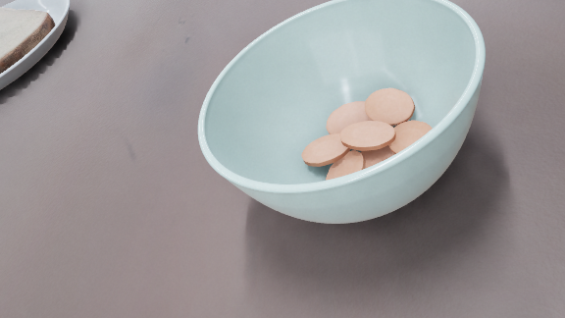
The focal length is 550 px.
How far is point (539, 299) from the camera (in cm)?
19.5
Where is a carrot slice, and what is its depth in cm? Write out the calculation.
Position in the image: (383, 100)
Opposite edges: (364, 106), (414, 106)
Apparent span = 414 - 364 = 50 px
Actual span ≈ 2.5 cm
Distance from the camera = focal length * actual span / apparent span = 550 * 2.5 / 50 = 27.5 cm
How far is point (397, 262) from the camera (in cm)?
22.6
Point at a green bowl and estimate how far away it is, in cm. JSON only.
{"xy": [403, 39], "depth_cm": 26.2}
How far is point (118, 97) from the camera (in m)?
0.411
